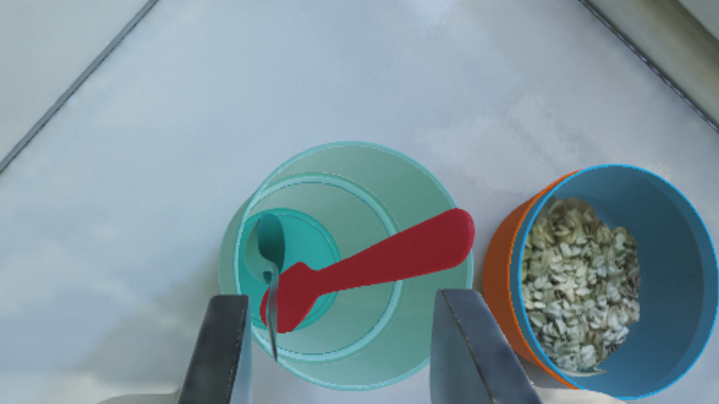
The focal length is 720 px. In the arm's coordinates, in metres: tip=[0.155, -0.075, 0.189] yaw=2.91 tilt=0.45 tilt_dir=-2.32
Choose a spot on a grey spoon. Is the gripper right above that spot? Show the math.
Grey spoon: pixel (267, 251)
Where the gripper would land: (193, 295)
Gap right in the picture ≈ 0.036 m
Gap up in the picture ≈ 0.023 m
Picture right, in the arm's axes = (cos(yaw), sin(yaw)) = (cos(2.91), sin(2.91)) = (-0.973, 0.230)
Picture up, in the arm's axes = (-sin(yaw), cos(yaw)) = (-0.230, -0.973)
Move = gap right * picture right + gap up * picture up = 0.036 * (-0.973, 0.230) + 0.023 * (-0.230, -0.973) = (-0.040, -0.014) m
Goal = tip + move = (0.155, -0.075) + (-0.040, -0.014) = (0.115, -0.089) m
Distance to move = sqrt((-0.040)^2 + (-0.014)^2) = 0.042 m
Lined up (within 0.02 m)? 0.042 >= 0.02, so no
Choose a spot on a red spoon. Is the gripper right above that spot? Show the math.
Red spoon: pixel (425, 240)
Where the gripper would land: (193, 295)
Gap right in the picture ≈ 0.068 m
Gap up in the picture ≈ 0.023 m
Picture right, in the arm's axes = (cos(yaw), sin(yaw)) = (cos(2.91), sin(2.91)) = (-0.973, 0.230)
Picture up, in the arm's axes = (-sin(yaw), cos(yaw)) = (-0.230, -0.973)
Move = gap right * picture right + gap up * picture up = 0.068 * (-0.973, 0.230) + 0.023 * (-0.230, -0.973) = (-0.071, -0.007) m
Goal = tip + move = (0.155, -0.075) + (-0.071, -0.007) = (0.084, -0.082) m
Distance to move = sqrt((-0.071)^2 + (-0.007)^2) = 0.071 m
Lined up (within 0.02 m)? 0.071 >= 0.02, so no
